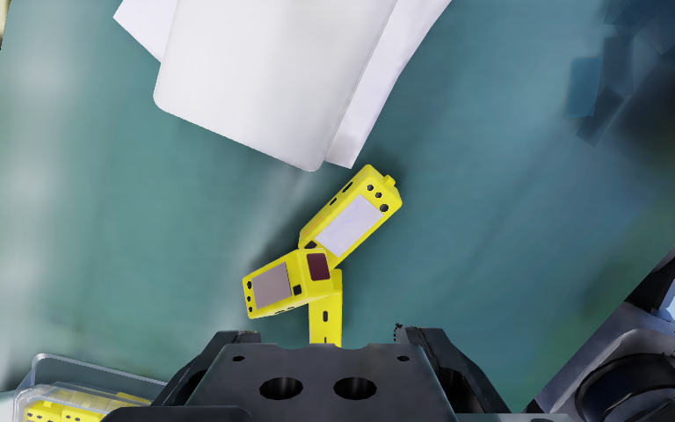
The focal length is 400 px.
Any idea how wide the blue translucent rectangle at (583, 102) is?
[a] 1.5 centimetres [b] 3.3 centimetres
[a]
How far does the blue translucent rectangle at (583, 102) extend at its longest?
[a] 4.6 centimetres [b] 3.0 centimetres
[b]
